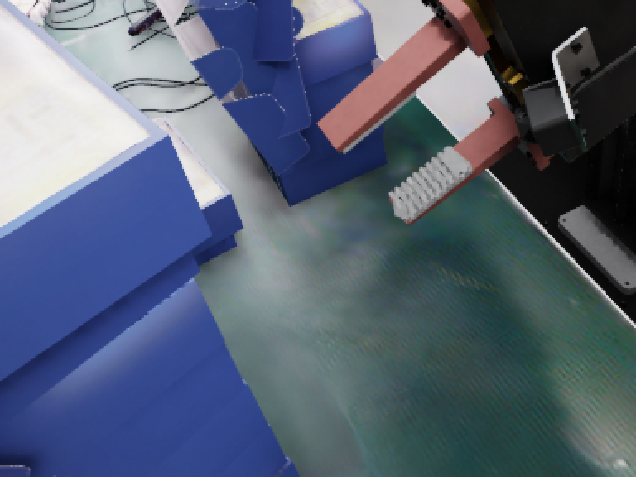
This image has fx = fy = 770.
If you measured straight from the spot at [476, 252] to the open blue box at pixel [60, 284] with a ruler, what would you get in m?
Estimated: 0.471 meters.
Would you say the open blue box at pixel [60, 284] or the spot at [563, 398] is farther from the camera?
The spot at [563, 398] is further.
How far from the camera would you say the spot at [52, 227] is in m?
Roughly 0.205 meters from the viewpoint.
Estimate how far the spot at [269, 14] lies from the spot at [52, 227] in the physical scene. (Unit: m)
0.385 meters
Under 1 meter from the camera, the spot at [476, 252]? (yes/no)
Yes.
